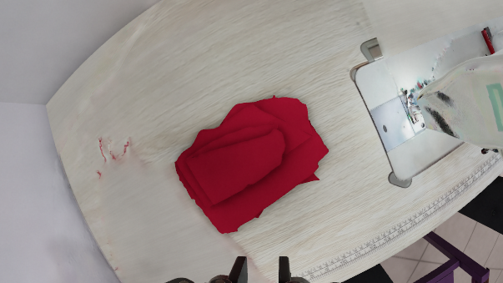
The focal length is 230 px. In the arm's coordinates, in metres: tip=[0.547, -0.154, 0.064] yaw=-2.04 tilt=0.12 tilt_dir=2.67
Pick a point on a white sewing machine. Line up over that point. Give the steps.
White sewing machine: at (452, 105)
Where the gripper would land: (271, 202)
Offset right in the image ≈ 0.176 m
Offset up in the image ≈ 0.124 m
Image right, in the arm's axes = (cos(yaw), sin(yaw)) = (cos(-2.04), sin(-2.04)) = (-0.452, -0.892)
Image up, in the arm's axes = (-sin(yaw), cos(yaw)) = (0.892, -0.452)
Move = offset right * image right + offset up * image up = 0.176 * (-0.452, -0.892) + 0.124 * (0.892, -0.452) = (0.031, -0.213) m
Goal = tip + move = (0.547, -0.154) + (0.031, -0.213) = (0.578, -0.367) m
Distance to move = sqrt(0.031^2 + (-0.213)^2) = 0.215 m
Lined up before the move (within 0.02 m)? 0.215 >= 0.02, so no
